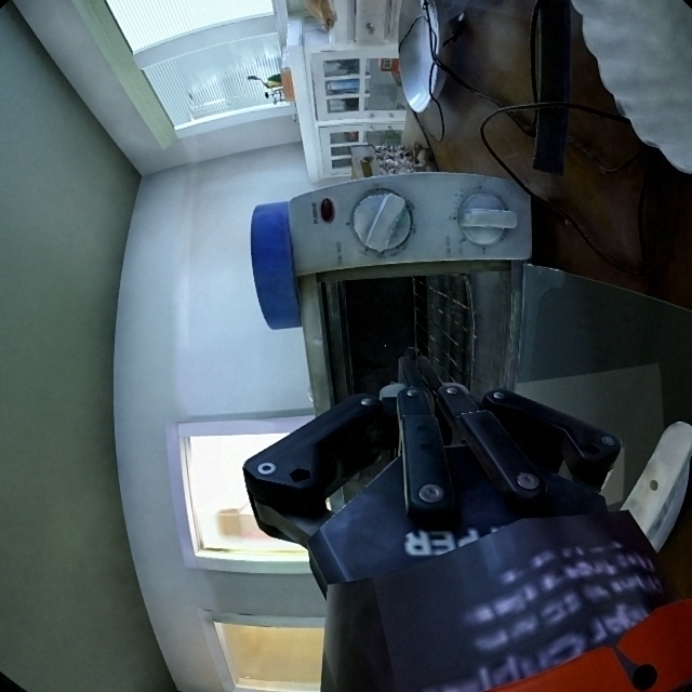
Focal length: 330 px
Of the spot at pixel (564, 234) and the spot at pixel (384, 500), which has the smaller depth?
Answer: The closer one is the spot at pixel (384, 500).
Which has the larger distance to the camera, the spot at pixel (270, 452) or the spot at pixel (357, 556)?
Answer: It's the spot at pixel (270, 452).
The spot at pixel (446, 616) vs the spot at pixel (278, 530), which is nearer the lens?
Answer: The spot at pixel (446, 616) is in front.
